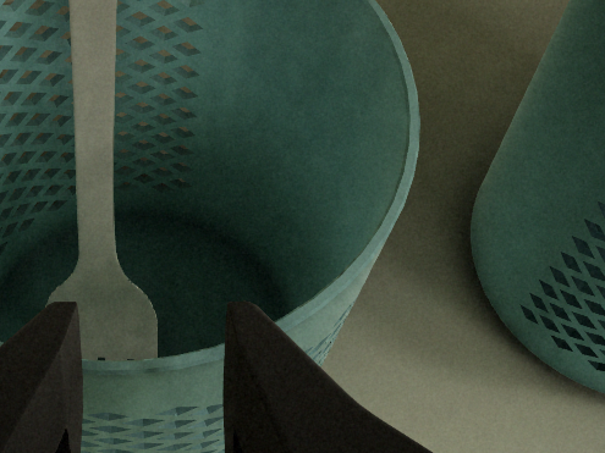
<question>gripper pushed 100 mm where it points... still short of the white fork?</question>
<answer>No</answer>
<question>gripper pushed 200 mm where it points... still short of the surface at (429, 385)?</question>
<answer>No</answer>
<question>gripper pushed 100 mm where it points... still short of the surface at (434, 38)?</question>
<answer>Yes</answer>
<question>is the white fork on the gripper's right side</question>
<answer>No</answer>
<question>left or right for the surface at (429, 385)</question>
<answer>right</answer>
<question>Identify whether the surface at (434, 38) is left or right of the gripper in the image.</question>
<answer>right</answer>
